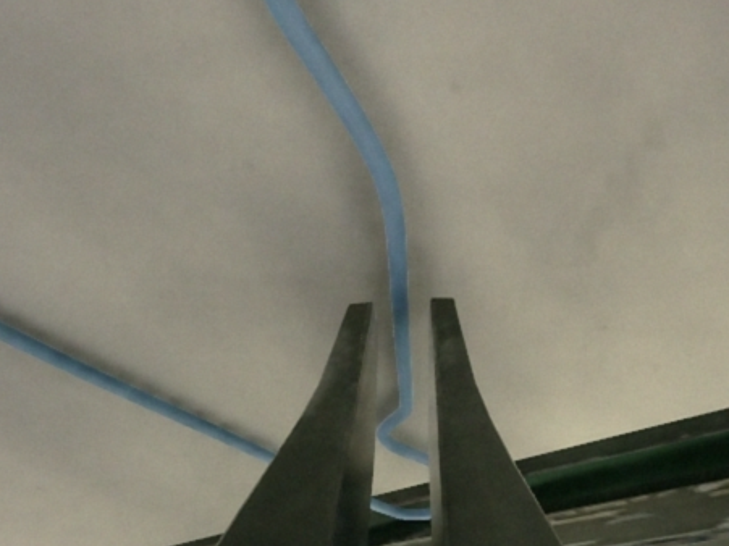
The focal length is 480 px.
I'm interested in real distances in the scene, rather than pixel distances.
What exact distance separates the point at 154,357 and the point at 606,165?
5.24 inches

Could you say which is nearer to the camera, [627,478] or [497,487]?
[497,487]

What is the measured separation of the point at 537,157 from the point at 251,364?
10.2cm

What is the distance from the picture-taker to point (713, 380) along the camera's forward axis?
0.13 meters

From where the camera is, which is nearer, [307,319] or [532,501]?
[532,501]

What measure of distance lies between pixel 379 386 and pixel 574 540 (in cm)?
14.5

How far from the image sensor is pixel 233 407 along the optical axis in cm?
16.7

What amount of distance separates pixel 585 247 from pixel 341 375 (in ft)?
0.20

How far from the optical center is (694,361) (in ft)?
0.42

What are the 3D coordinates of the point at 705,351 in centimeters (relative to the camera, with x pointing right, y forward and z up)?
(9.5, 12.3, -2.2)

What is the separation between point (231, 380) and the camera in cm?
15.5

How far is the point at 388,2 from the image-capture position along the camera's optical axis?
75 millimetres

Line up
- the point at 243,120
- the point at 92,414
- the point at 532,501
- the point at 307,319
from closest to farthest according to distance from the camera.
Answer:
1. the point at 532,501
2. the point at 243,120
3. the point at 307,319
4. the point at 92,414

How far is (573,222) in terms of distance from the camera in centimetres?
9.9

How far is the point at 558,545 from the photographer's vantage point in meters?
0.06

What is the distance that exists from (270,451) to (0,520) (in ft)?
0.57

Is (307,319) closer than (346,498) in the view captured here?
No

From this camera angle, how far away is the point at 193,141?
9.7 centimetres

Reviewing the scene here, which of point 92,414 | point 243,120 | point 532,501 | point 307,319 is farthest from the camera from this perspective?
point 92,414

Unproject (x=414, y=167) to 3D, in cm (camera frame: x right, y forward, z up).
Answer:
(1.0, 9.5, 2.1)

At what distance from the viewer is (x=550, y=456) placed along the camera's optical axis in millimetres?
197

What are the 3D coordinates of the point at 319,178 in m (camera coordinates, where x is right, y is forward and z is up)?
(-0.009, 0.099, 0.019)

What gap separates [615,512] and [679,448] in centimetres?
3.9
